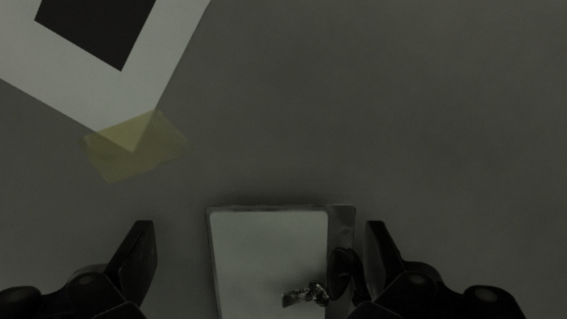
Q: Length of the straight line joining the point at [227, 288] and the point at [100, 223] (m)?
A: 0.071 metres
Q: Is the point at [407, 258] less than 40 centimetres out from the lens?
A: yes
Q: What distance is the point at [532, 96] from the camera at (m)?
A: 0.185 metres
